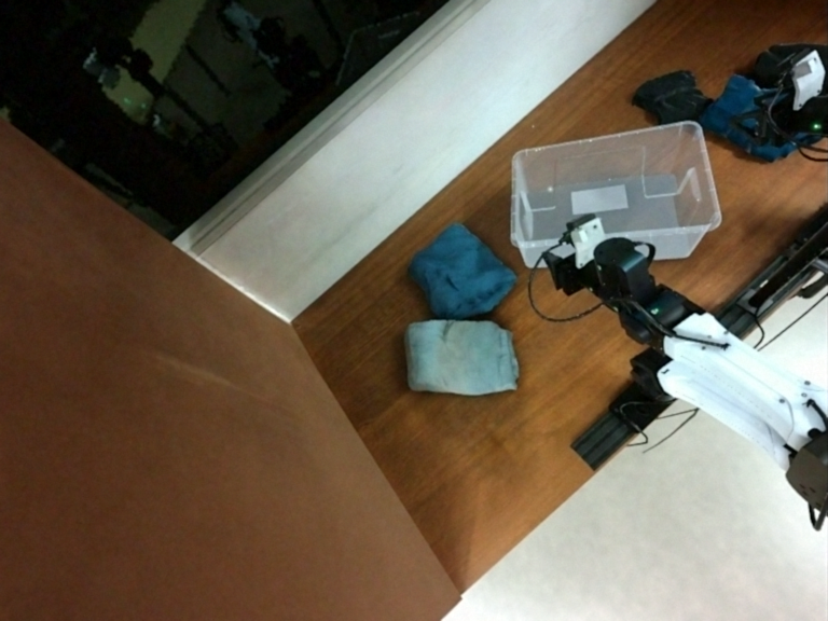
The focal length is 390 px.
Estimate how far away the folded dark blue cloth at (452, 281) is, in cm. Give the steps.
Actual size ≈ 20.1 cm
Opposite edges: (429, 301), (490, 250)
Size in pixels = √((490 − 429)² + (301 − 250)²) = 80 px
Distance = focal length × actual size / size in pixels = 390 × 20.1 / 80 = 98.0 cm
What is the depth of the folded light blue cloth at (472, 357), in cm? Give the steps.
Actual size ≈ 24.8 cm
Opposite edges: (406, 357), (515, 357)
Size in pixels = 515 − 406 = 109 px
Distance = focal length × actual size / size in pixels = 390 × 24.8 / 109 = 88.7 cm
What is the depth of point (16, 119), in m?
0.607
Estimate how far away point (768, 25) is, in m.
1.026
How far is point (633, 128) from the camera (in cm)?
103.8
